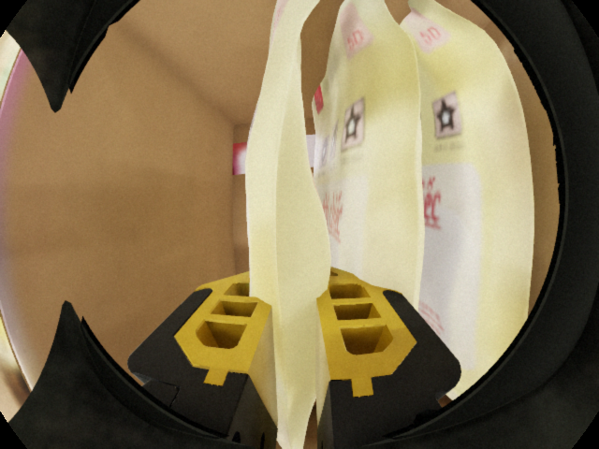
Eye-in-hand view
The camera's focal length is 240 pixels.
The estimated depth of the yellow plastic bag at column 299, row 241 from the camera is 2 in.
Out of the point at column 460, row 270 and the point at column 525, row 344, closest to the camera is the point at column 525, row 344.
Looking through the camera, the point at column 348, row 118 is about 3 in away.
The distance between the lens and the point at column 377, row 147 is 3 in.
By my estimate, the point at column 134, row 292 is 4 in from the camera.
The 3D distance between the point at column 377, row 147 and the point at column 525, row 344 comes to 3 in.
